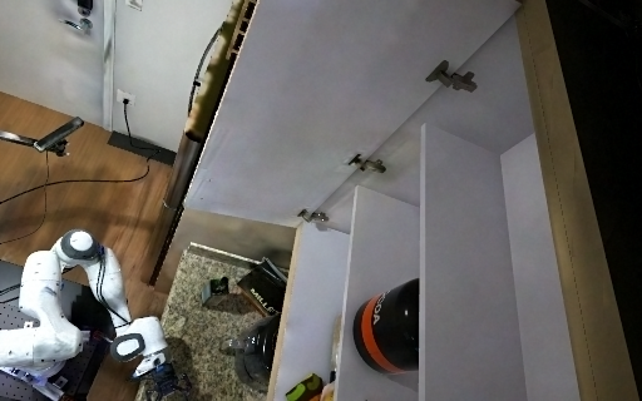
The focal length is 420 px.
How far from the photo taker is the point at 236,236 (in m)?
1.746

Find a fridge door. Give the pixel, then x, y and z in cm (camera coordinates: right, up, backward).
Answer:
[161,228], at (-69.9, -12.3, -184.4)

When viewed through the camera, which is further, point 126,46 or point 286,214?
point 126,46

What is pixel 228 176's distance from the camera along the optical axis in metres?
1.220

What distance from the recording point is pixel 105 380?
7.779ft

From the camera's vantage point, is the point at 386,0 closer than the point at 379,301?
Yes

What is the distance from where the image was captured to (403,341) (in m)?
0.872

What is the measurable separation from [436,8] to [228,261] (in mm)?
1516

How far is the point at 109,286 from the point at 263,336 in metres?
0.581

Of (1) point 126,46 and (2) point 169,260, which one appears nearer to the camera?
(2) point 169,260

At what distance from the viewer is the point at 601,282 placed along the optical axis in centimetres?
43.5

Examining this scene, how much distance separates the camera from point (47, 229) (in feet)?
8.427

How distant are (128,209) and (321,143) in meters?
2.183

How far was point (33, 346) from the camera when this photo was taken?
1273 mm

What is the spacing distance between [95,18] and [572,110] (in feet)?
7.762

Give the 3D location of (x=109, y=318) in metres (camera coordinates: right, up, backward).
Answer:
(-0.898, -0.503, -1.793)

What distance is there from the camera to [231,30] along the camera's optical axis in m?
1.509

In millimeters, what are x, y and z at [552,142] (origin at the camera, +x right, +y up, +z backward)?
(305, 77, -556)
